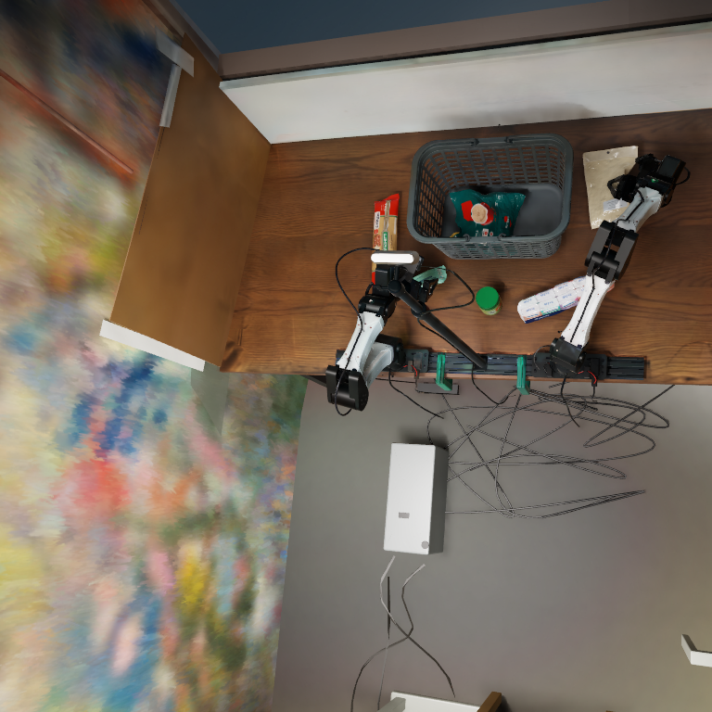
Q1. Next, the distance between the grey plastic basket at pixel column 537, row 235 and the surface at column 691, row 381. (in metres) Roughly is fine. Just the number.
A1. 0.6

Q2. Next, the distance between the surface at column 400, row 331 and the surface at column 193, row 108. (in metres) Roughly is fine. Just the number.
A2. 0.9

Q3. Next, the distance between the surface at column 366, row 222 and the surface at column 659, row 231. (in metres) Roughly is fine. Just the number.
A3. 0.9

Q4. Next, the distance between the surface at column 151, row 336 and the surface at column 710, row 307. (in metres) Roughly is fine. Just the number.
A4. 1.5

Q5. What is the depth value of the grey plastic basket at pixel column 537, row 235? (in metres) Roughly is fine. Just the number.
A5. 1.9

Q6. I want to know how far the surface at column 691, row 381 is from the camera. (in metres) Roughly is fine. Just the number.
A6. 2.0

